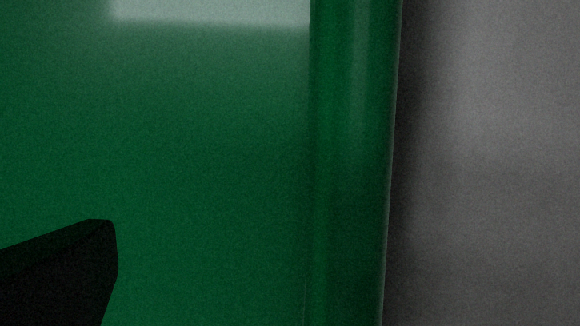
what's the in-plane offset to the spot at pixel column 447, row 304 from the tool tip's line
Report lengths in millimeters. Don't use digits. -> right twenty-three millimetres, down thirty-nine millimetres
Forward distance along the approach axis, fingertips to the spot at pixel column 447, row 304, in millimeters? Don't use digits. -> fifty millimetres
Robot, how far are your fingertips from the spot at pixel column 142, row 237, in millimeters? Don't use digits. -> ninety-two millimetres
Which way should I jog the tool to line it up with the spot at pixel column 441, row 204, left or right? -> right
how far do I still have to push forward to be even with the spot at pixel column 441, row 204
Report lengths in millimeters. Don't use digits. -> fifty-five millimetres
